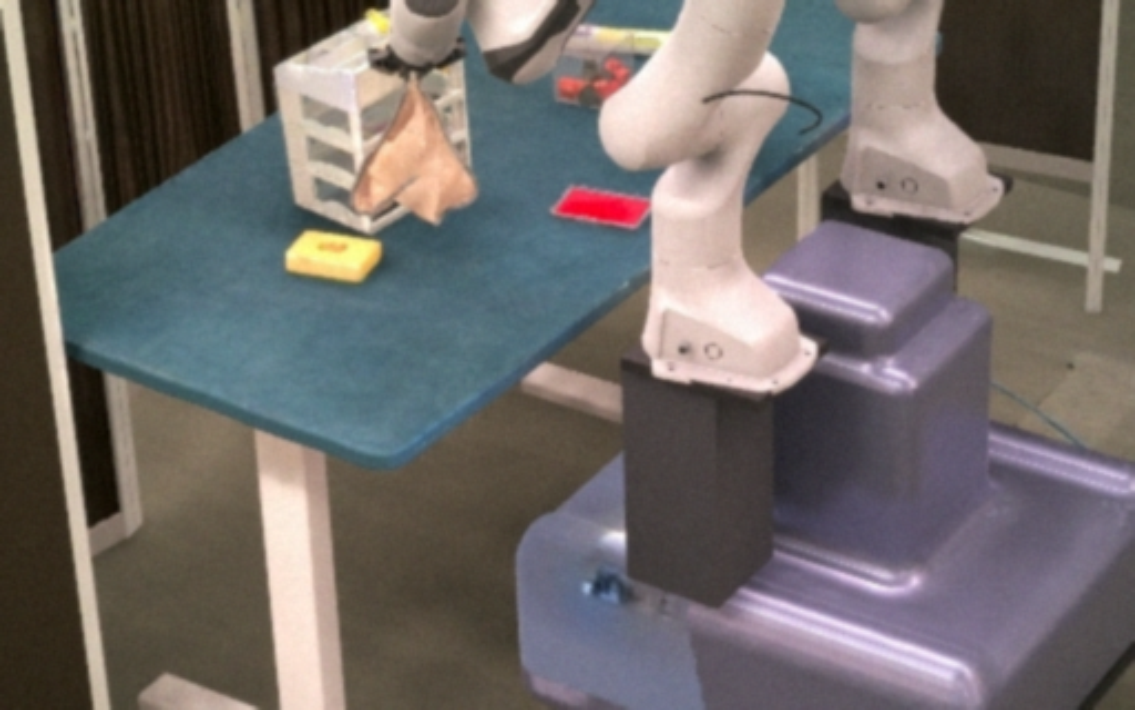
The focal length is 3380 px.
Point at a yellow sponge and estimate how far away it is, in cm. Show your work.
Pixel: (318, 260)
Edges: (288, 250), (378, 265)
Apparent span = √((378 − 288)² + (265 − 250)²) = 91 px
True span ≈ 12.1 cm
Depth = focal length × true span / apparent span = 3380 × 12.1 / 91 = 449.4 cm
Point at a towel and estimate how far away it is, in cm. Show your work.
Pixel: (402, 160)
Edges: (350, 192), (449, 138)
Apparent span = √((449 − 350)² + (192 − 138)²) = 113 px
True span ≈ 14.9 cm
Depth = focal length × true span / apparent span = 3380 × 14.9 / 113 = 445.7 cm
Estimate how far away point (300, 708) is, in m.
4.70
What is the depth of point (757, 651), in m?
4.39
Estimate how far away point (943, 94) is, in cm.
568.4
